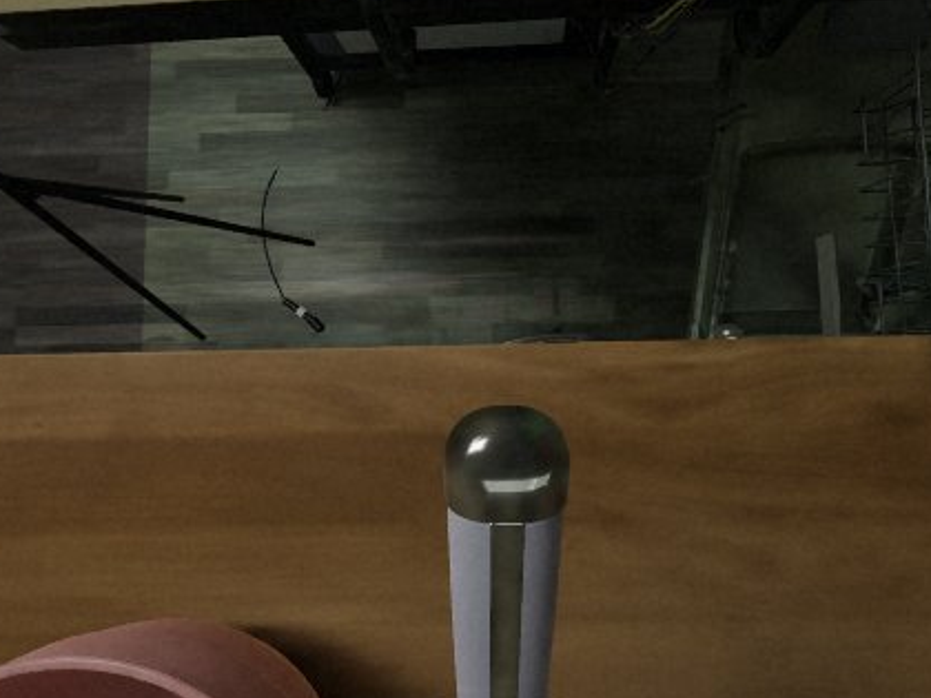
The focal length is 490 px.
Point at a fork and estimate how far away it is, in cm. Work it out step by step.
Location: (499, 619)
Edge pixels: (452, 628), (554, 628)
Span in the image = 554 - 452 = 102 px
True span ≈ 1.2 cm
Depth = focal length * true span / span in the image = 490 * 1.2 / 102 = 5.8 cm
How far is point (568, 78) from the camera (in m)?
1.213
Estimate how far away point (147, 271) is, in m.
1.202
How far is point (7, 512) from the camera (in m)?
0.271
